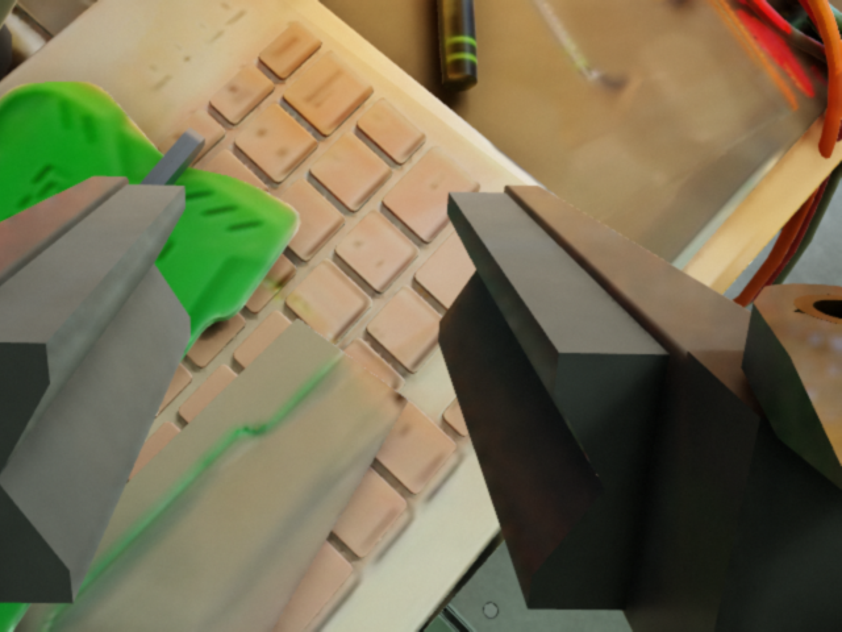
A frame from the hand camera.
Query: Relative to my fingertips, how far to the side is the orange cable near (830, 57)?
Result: Right by 12.9 centimeters.
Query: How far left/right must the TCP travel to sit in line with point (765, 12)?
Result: Right by 11.8 centimeters.
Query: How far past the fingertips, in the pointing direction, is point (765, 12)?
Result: Roughly 12.8 centimeters.
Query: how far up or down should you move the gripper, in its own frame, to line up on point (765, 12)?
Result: Up by 3.3 centimeters.
